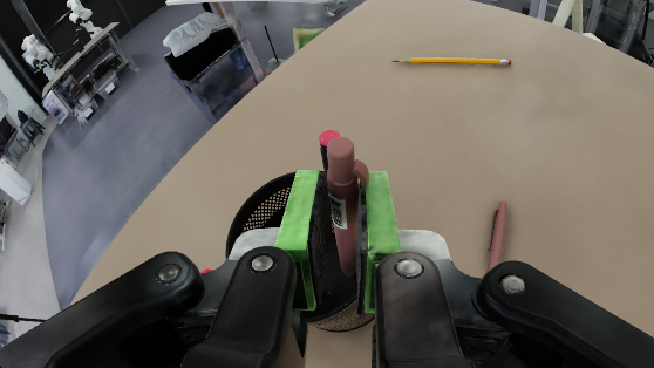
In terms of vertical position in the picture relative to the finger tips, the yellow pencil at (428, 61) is further up.
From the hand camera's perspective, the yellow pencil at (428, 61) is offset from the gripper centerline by 23 mm up.
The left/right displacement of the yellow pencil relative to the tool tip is 98 mm right.
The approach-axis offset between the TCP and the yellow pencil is 290 mm.
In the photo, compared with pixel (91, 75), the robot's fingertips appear lower.
